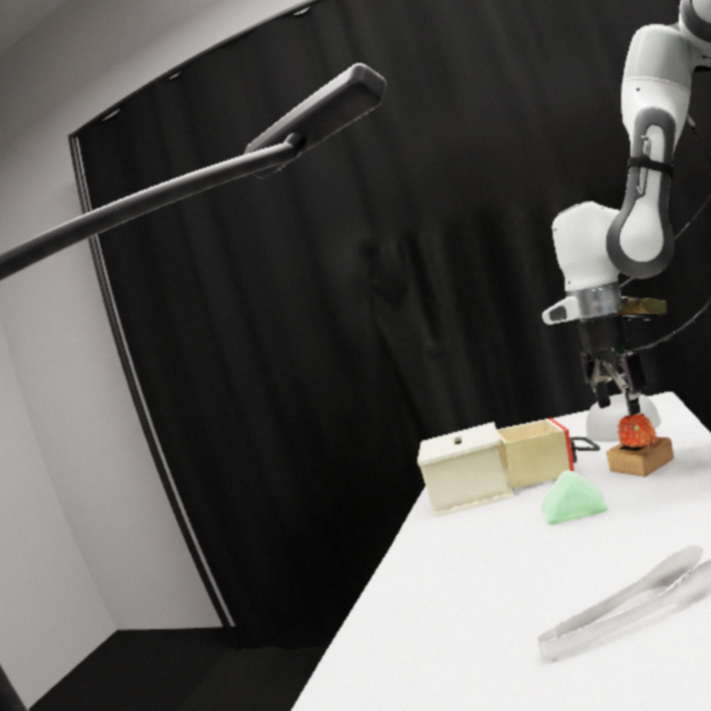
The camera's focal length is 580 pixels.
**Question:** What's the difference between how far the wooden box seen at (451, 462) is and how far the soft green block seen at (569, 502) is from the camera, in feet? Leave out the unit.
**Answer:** 0.6

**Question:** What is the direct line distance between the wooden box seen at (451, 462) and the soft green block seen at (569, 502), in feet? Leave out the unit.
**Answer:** 0.8

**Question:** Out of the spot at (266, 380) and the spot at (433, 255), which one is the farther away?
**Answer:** spot at (266, 380)

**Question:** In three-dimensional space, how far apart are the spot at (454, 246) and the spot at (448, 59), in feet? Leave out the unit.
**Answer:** 1.9

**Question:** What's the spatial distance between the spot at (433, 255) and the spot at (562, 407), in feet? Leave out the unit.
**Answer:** 1.9

